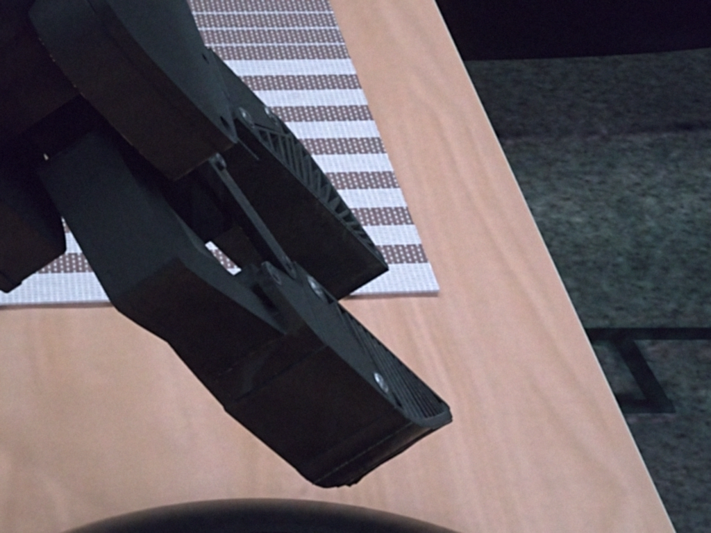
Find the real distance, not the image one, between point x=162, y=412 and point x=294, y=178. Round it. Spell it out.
fifteen centimetres
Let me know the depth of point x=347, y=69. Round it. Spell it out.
eighty-two centimetres
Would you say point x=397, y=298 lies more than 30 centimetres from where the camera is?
yep
